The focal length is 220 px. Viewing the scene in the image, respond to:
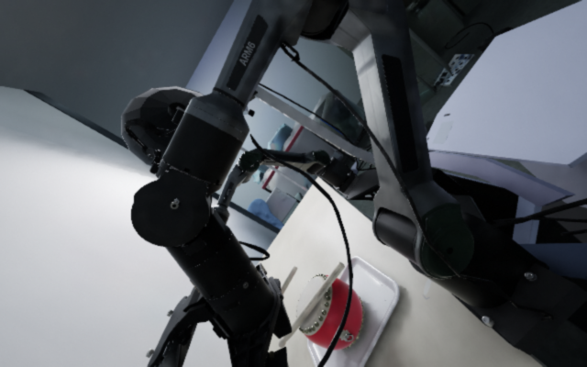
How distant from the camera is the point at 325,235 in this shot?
83.3 cm

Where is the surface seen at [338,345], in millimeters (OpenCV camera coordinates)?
(89, 317, 434)

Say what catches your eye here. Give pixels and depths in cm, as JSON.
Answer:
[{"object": "wooden drumstick", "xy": [297, 321], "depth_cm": 45.6}]

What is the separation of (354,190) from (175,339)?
669 mm

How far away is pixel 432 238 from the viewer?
0.683 ft

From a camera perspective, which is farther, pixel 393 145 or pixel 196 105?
pixel 393 145

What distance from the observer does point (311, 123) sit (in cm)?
52.2

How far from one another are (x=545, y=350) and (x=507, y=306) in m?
0.864

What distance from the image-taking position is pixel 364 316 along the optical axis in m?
0.470

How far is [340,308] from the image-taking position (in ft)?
1.429

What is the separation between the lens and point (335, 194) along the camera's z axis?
956mm

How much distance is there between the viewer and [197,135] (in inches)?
7.12

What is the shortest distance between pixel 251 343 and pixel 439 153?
0.641 meters

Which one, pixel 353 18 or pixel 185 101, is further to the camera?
pixel 185 101

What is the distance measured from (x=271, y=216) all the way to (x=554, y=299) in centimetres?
207.0

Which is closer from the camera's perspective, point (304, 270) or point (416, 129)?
point (416, 129)

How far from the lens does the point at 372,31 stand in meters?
0.204

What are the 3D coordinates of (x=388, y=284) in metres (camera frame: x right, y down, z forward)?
(0.197, 0.210, 0.460)
